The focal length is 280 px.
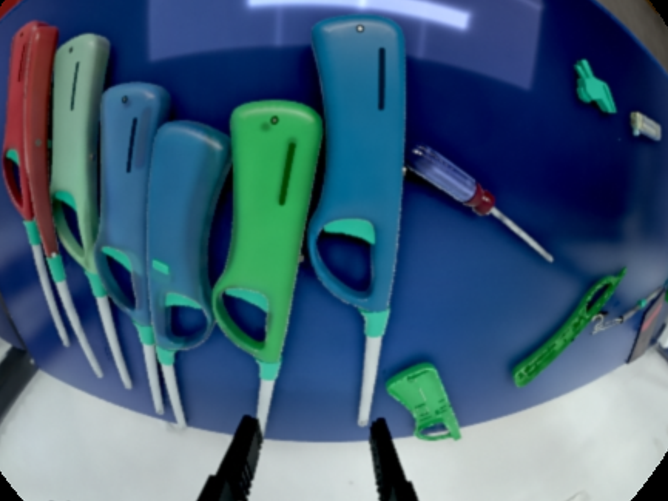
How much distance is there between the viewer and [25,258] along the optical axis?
0.430 ft

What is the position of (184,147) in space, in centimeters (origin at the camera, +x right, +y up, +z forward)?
(-6.2, 4.3, 9.8)

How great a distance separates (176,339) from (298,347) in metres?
0.080

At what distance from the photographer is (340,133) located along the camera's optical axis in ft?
0.332

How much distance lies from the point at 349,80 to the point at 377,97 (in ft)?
0.042

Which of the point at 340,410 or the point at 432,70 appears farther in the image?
the point at 340,410

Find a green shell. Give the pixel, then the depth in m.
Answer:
(428, 403), 0.199 m

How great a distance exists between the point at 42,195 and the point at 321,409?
245 mm

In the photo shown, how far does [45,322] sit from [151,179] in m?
0.236

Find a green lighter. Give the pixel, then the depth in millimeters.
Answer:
(266, 176), 106 millimeters

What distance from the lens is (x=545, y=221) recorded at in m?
0.140

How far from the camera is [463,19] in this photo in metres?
0.093

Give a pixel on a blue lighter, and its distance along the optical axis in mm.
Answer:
(190, 199), 108 mm

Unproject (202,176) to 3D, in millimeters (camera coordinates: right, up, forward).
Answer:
(-55, 31, 103)

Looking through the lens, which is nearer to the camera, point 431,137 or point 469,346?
point 431,137

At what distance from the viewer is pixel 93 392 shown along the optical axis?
200mm

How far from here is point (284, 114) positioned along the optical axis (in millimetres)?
96

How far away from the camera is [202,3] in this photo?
0.084 m

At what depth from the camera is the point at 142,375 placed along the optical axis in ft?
0.591
